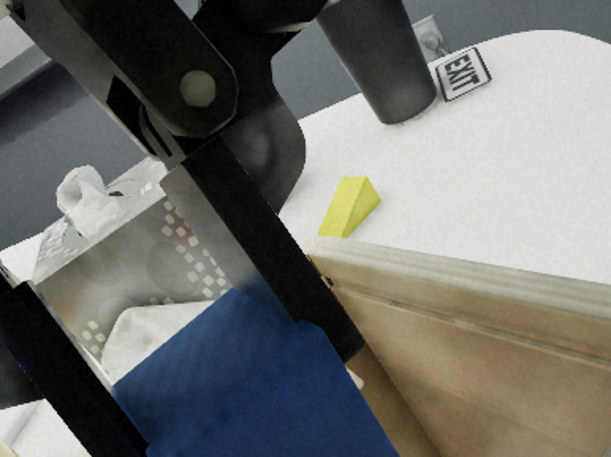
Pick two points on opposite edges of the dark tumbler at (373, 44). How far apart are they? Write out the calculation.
Actual size: about 6.7 cm
Edge pixels: (340, 61), (411, 25)
Apparent size = sqrt((411 - 340)^2 + (61 - 25)^2) = 80 px
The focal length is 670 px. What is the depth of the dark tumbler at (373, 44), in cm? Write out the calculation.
Depth = focal length * actual size / apparent size = 670 * 6.7 / 80 = 56.1 cm
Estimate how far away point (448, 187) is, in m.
0.487
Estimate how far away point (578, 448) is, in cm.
17.4
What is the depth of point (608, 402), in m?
0.149
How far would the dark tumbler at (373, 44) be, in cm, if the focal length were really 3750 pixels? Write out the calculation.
Depth = focal length * actual size / apparent size = 3750 * 6.7 / 80 = 314.1 cm
